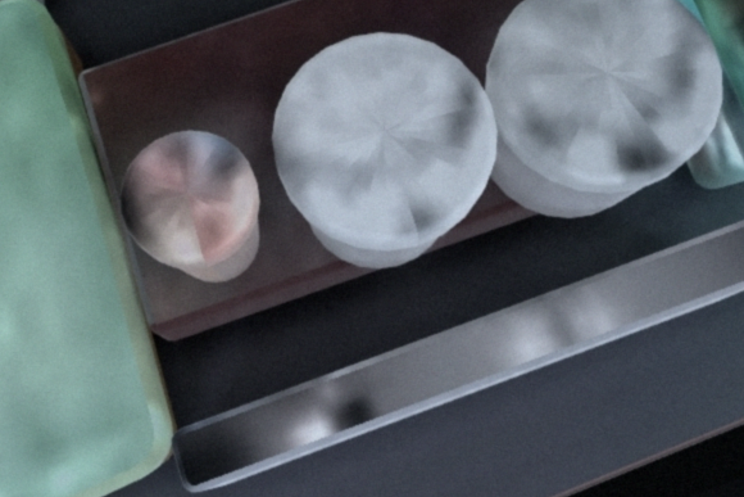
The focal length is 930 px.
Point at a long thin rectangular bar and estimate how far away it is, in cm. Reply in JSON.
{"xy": [379, 388], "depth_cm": 21.7}
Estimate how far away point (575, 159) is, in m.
0.20
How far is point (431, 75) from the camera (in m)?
0.20
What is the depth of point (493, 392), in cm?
26.3
